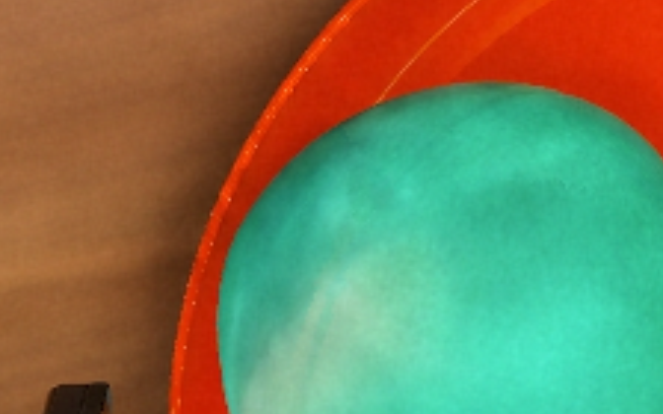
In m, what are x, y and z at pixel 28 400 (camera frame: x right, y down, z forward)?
(-0.048, 0.031, 0.224)

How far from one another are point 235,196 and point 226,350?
0.024 meters

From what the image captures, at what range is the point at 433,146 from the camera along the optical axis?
16.7 centimetres

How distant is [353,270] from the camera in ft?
0.532

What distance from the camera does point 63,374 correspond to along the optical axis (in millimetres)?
223

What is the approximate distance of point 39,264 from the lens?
21.8cm

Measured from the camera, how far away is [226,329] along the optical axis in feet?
0.594

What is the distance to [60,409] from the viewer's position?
143mm

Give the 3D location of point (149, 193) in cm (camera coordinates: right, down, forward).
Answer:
(-2.7, -0.2, 21.6)

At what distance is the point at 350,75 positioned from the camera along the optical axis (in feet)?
0.666

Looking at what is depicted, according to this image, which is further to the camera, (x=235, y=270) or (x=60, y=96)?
(x=60, y=96)

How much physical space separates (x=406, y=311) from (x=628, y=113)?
0.224 feet

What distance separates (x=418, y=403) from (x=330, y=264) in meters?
0.019

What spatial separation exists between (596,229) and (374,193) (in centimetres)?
2.5

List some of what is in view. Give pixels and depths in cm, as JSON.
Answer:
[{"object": "green ball toy", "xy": [415, 306], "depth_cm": 15.8}]

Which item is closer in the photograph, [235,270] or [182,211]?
[235,270]

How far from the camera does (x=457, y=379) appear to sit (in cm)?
15.8
